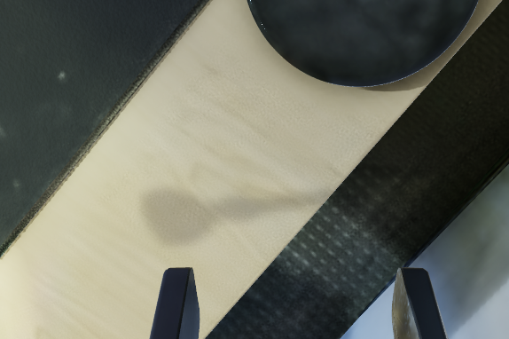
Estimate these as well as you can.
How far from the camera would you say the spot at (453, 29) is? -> 26.8 centimeters
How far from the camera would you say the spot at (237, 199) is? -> 32.1 centimeters
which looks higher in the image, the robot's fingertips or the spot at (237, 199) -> the spot at (237, 199)
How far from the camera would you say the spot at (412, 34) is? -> 26.9 centimeters
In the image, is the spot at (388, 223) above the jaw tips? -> yes
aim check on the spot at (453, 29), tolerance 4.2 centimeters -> no
